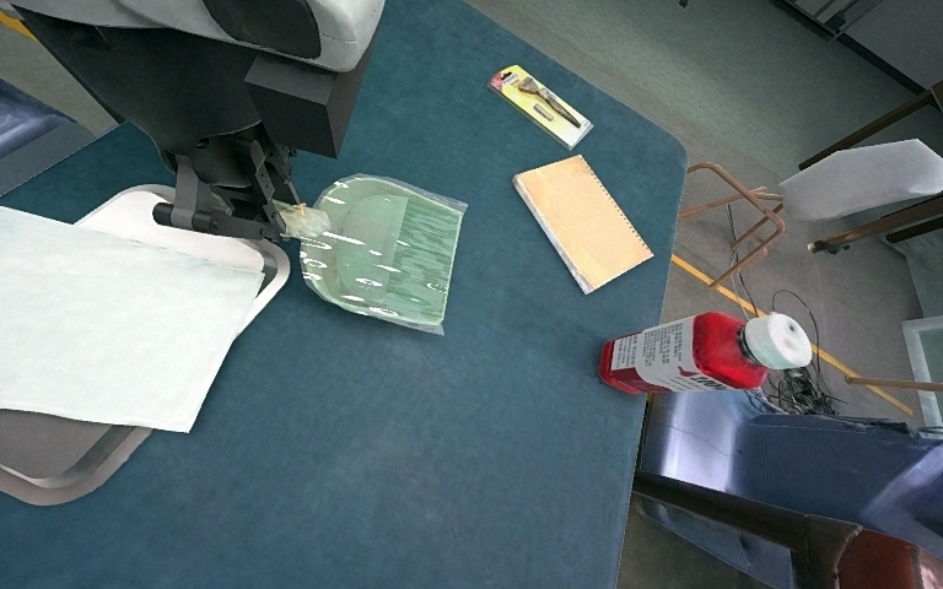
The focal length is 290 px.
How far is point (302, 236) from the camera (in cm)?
24.5
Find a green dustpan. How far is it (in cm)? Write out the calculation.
Pixel: (377, 253)
Edges: (286, 224), (452, 265)
Span in the image = sqrt((452 - 286)**2 + (265 - 224)**2) = 171 px
Actual span ~ 15.1 cm
Distance from the camera = focal length * actual span / span in the image = 290 * 15.1 / 171 = 25.6 cm
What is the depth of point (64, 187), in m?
0.288
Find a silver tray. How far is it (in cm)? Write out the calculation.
Pixel: (90, 450)
Edges: (65, 502), (77, 419)
Span in the image = sqrt((77 - 65)**2 + (502 - 419)**2) = 84 px
Actual span ~ 6.0 cm
Distance from the camera = focal length * actual span / span in the image = 290 * 6.0 / 84 = 20.7 cm
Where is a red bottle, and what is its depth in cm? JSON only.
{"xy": [695, 365], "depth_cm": 25.4}
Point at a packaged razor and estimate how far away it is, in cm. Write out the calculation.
Pixel: (538, 95)
Edges: (497, 72), (582, 138)
Span in the image = sqrt((582 - 497)**2 + (138 - 72)**2) = 108 px
Actual span ~ 19.6 cm
Distance from the camera = focal length * actual span / span in the image = 290 * 19.6 / 108 = 52.6 cm
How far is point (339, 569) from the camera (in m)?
0.245
